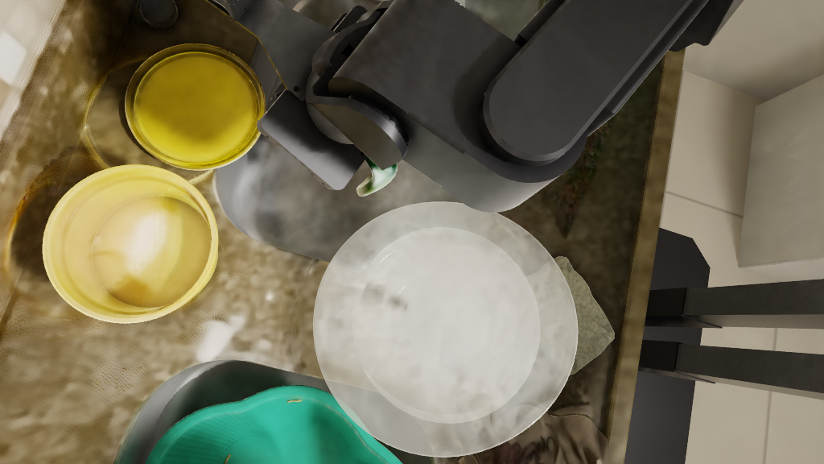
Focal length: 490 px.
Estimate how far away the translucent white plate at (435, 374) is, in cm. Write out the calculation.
Real span ≈ 22.9 cm
Opposite edges: (327, 386), (559, 269)
Apparent span = √((559 − 327)² + (386 − 269)²) = 260 px
Distance from the camera = focal length × real span ÷ apparent span = 490 × 22.9 ÷ 260 = 43.2 cm
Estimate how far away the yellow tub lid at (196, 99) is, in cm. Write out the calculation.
Real span ≈ 11.8 cm
Opposite edges: (181, 168), (208, 45)
Apparent span = √((208 − 181)² + (168 − 45)²) = 126 px
Distance from the camera = focal length × real span ÷ apparent span = 490 × 11.8 ÷ 126 = 45.9 cm
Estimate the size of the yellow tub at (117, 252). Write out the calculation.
Real span ≈ 11.3 cm
Opposite edges: (130, 164), (130, 323)
Apparent span = 323 − 164 = 159 px
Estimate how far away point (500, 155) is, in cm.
20.5
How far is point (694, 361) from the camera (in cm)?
77.4
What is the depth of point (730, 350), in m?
0.716
